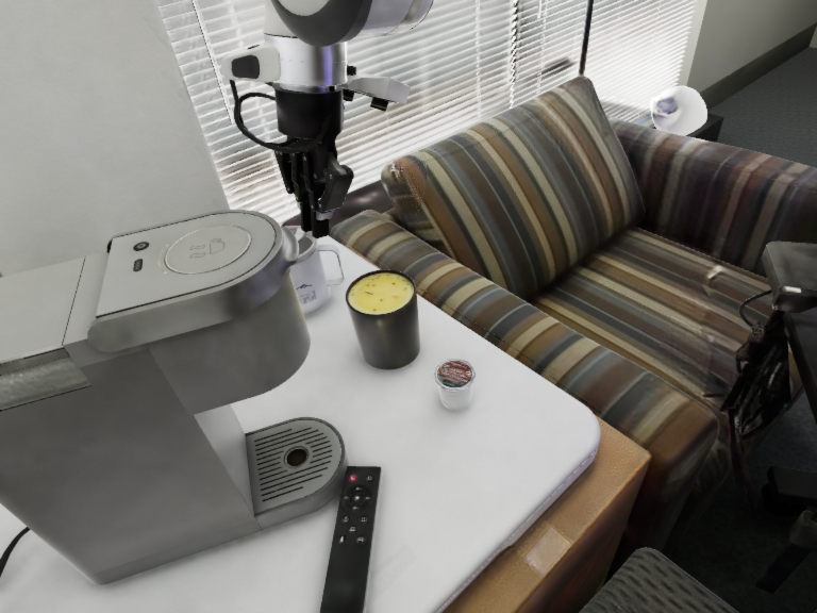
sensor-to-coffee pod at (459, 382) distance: 0.610 meters
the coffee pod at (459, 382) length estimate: 0.062 meters
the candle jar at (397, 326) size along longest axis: 0.130 meters
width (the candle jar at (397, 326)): 0.081 meters
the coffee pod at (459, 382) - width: 0.041 meters
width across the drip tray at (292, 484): 0.104 meters
